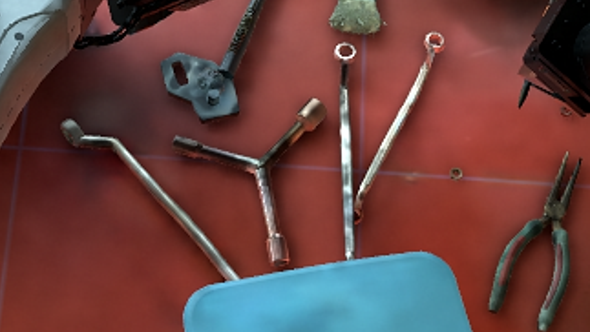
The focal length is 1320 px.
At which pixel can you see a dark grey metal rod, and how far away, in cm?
[218,101], 118.4 cm

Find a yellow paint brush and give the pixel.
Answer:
(351, 4)

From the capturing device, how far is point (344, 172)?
1.163 m

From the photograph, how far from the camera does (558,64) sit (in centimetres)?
98.5

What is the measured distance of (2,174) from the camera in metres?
1.155

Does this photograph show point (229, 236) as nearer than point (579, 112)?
No

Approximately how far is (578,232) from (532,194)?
2.04 inches

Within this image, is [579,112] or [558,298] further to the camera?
[558,298]

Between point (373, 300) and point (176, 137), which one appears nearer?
point (373, 300)

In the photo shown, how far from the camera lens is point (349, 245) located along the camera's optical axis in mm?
1127

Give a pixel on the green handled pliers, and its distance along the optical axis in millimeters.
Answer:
(561,252), 1153 millimeters

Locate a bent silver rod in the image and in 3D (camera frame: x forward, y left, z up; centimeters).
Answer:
(214, 256), at (111.8, 6.8, -7.7)

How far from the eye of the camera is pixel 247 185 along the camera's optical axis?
116.9 cm

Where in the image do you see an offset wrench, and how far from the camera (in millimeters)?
(344, 139), 1180 millimeters

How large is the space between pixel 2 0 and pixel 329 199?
0.515m

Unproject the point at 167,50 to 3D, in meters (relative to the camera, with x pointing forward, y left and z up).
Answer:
(1.218, 0.117, 0.107)

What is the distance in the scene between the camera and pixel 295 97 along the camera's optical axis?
120.8cm

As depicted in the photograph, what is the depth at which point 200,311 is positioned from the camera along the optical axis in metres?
0.976

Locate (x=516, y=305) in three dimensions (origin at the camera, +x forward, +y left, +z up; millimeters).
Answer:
(1143, -189, -120)

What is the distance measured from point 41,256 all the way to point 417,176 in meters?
0.339

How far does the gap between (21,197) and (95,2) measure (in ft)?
1.380

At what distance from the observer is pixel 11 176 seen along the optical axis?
1155mm
